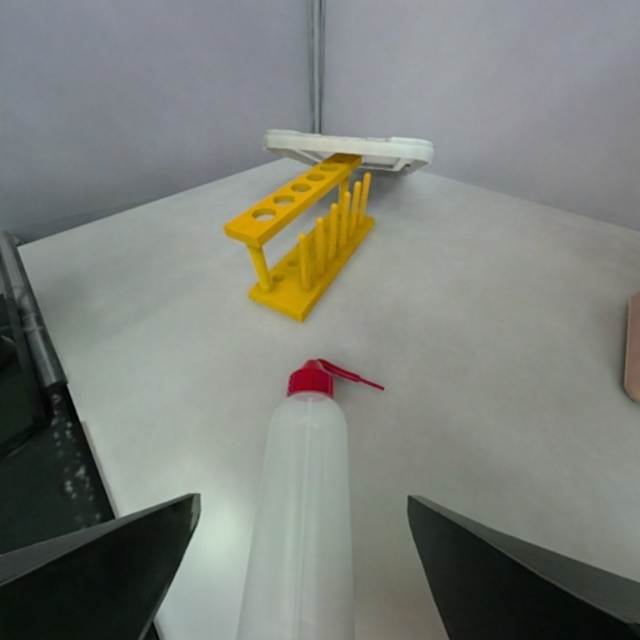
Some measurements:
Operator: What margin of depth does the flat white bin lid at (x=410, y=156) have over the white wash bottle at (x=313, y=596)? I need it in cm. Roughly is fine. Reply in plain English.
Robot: Compared with the white wash bottle at (x=313, y=596), the flat white bin lid at (x=410, y=156) is farther from the lens by 14cm.
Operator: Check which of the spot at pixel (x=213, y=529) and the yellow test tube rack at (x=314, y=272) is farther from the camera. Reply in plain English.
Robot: Seen from the camera, of the spot at pixel (x=213, y=529) and the yellow test tube rack at (x=314, y=272) the further one is the yellow test tube rack at (x=314, y=272).
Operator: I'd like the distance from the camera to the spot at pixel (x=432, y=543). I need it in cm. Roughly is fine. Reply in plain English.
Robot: Along the camera's viewing axis, the spot at pixel (x=432, y=543) is 6cm out.
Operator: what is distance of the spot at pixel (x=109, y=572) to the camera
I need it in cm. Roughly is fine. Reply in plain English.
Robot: The picture puts the spot at pixel (x=109, y=572) at a depth of 5cm.
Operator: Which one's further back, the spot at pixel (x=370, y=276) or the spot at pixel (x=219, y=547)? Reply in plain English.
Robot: Of the spot at pixel (x=370, y=276) and the spot at pixel (x=219, y=547), the one with the larger depth is the spot at pixel (x=370, y=276).
